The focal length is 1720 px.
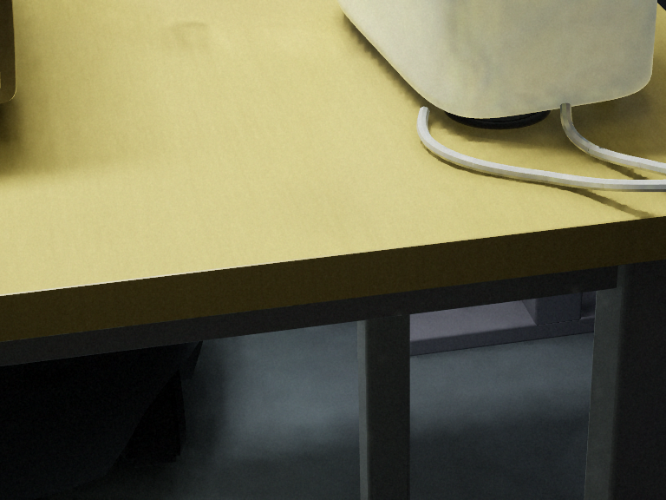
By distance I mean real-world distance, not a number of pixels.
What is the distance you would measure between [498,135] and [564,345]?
4.076ft

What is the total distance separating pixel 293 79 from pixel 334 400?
1083 mm

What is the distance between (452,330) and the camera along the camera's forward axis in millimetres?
2113

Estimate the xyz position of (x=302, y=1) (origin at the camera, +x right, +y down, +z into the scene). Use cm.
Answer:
(-1.9, -15.7, 109.0)

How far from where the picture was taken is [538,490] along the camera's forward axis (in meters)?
1.869

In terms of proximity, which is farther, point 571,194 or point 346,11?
point 346,11

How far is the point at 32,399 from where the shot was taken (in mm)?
1700

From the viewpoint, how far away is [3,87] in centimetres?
90.8

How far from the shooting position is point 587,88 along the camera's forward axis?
0.909 metres

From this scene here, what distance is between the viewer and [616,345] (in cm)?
90.7

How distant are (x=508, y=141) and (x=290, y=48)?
0.179 m

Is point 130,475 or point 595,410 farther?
point 130,475

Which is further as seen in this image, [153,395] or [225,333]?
[153,395]

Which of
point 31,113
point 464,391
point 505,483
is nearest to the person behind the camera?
point 31,113

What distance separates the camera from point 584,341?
213.0cm

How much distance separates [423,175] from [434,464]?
1.081m

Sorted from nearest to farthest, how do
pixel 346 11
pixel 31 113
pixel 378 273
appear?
pixel 378 273, pixel 31 113, pixel 346 11

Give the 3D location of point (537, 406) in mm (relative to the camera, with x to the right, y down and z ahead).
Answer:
(238, 182, 2009)

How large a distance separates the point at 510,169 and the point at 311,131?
11.8cm

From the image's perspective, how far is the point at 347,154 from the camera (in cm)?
89.6

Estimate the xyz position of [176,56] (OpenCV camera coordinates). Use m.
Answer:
(-0.092, -0.114, 1.015)

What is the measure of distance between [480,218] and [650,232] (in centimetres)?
8.2

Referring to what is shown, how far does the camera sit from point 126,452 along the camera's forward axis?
73.11 inches
